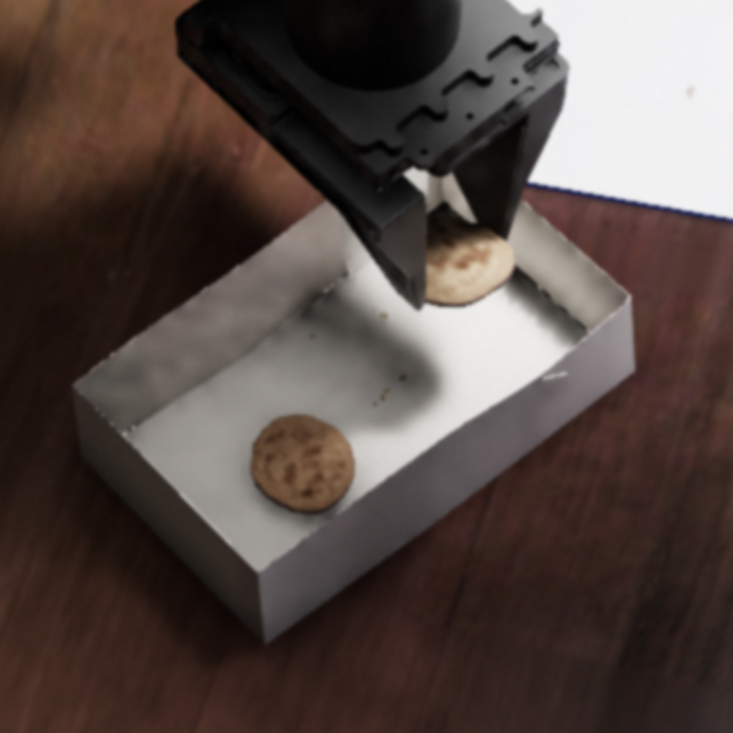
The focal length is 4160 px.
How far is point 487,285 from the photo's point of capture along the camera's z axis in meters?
1.412

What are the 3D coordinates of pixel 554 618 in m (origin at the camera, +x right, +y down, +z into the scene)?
(0.064, 0.086, 1.422)

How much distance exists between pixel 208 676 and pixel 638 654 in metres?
0.146

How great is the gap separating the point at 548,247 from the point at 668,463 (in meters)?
0.087

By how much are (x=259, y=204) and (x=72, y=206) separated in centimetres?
6.9

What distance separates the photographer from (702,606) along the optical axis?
1422 mm

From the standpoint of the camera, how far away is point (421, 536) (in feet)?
4.731

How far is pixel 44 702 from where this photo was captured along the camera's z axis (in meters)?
1.410

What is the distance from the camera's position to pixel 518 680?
4.621ft

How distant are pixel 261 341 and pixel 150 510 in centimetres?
8.7

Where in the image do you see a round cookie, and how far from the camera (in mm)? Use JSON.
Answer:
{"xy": [307, 467], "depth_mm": 1446}

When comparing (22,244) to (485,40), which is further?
(22,244)

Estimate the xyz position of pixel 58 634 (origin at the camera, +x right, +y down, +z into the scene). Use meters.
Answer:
(-0.106, 0.092, 1.425)

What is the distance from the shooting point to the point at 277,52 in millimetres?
1340

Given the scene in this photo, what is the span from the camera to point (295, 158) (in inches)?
53.23

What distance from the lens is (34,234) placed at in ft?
4.990
